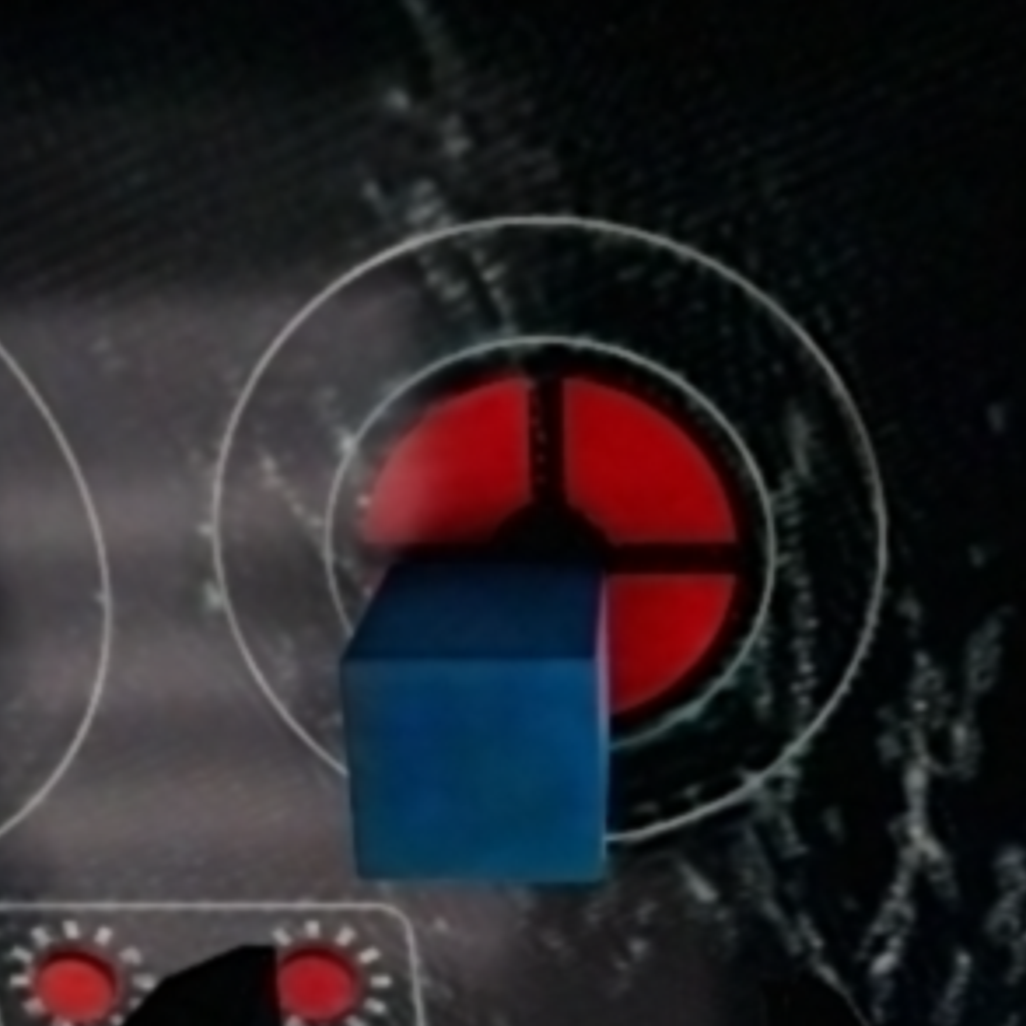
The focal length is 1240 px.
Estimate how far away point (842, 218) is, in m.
0.153
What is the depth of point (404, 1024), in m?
0.195
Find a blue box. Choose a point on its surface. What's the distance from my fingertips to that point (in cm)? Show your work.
Where the fingertips would meet: at (521, 1022), depth ≈ 13.5 cm
Blue box: at (467, 656), depth ≈ 14.1 cm
Ahead = object depth - fingertip depth = 14.1 - 13.5 = 0.6 cm
Right of the fingertips ≈ -0.7 cm
Down from the fingertips ≈ -3.9 cm
Distance = √(ahead² + right² + down²) = √(0.6² + (-0.7)² + (-3.9)²) = 4.0 cm
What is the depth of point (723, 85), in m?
0.148
